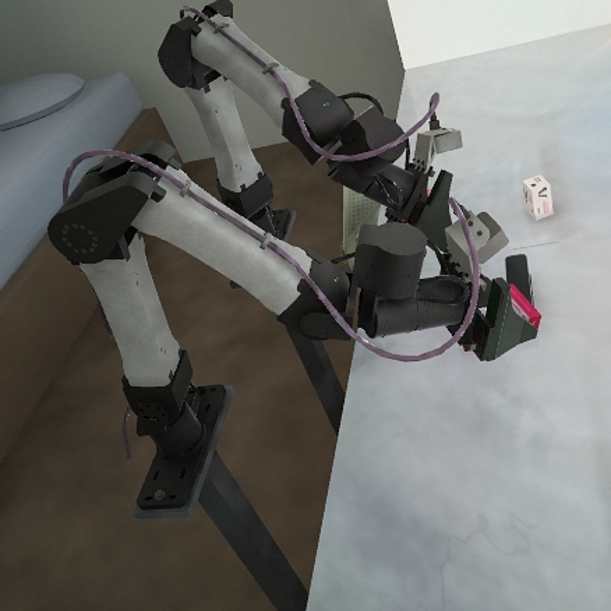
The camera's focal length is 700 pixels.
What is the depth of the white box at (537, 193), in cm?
116.1
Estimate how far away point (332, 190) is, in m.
2.659
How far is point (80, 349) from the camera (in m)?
2.319
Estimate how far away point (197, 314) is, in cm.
228.1
